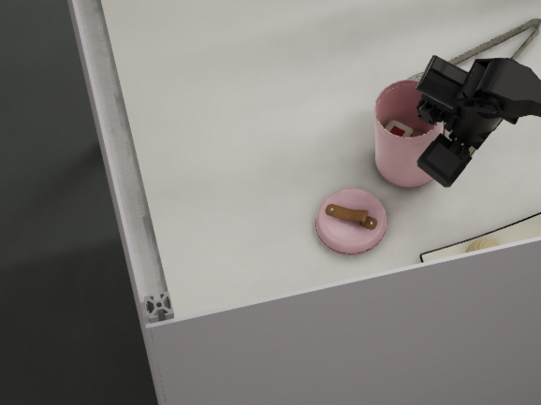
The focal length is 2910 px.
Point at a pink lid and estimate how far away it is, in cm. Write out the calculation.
Location: (364, 228)
Edge pixels: (315, 222), (387, 222)
Span in pixels = 387 − 315 = 72 px
Actual span ≈ 11.0 cm
Depth = focal length × actual span / span in pixels = 2910 × 11.0 / 72 = 444.6 cm
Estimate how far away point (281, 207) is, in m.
4.509
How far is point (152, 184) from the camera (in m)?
4.543
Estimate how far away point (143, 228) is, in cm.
452.1
